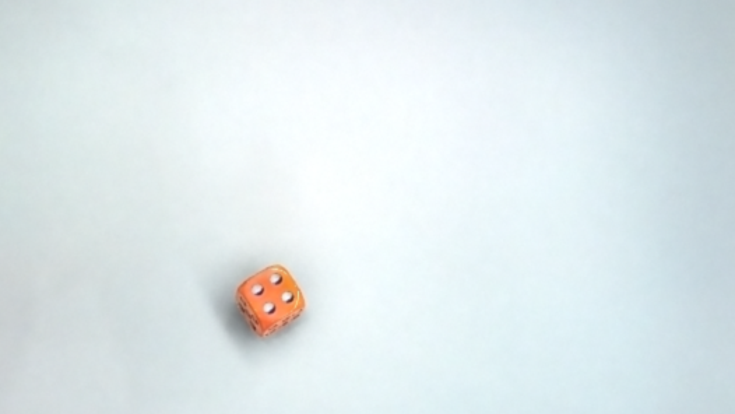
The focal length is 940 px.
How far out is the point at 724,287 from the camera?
246mm

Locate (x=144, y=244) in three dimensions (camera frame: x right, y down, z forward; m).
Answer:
(-0.052, 0.009, 0.219)

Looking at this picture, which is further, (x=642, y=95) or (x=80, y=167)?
(x=642, y=95)

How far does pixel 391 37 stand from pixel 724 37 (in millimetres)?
99

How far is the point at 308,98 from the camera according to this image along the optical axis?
24.2 centimetres

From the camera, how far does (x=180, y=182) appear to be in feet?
0.74

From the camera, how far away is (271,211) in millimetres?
228

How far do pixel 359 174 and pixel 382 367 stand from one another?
0.160 ft

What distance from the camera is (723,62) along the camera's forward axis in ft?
0.90

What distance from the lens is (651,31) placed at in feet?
0.90

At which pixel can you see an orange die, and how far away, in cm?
[271,298], 20.8 cm

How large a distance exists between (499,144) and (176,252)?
0.290ft

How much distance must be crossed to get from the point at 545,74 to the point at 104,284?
0.427ft

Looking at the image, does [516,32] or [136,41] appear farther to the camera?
[516,32]

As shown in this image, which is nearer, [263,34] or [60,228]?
[60,228]

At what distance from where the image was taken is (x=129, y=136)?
0.23 m

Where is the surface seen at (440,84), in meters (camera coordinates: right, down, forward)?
(0.019, -0.033, 0.252)

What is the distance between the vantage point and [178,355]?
0.692ft
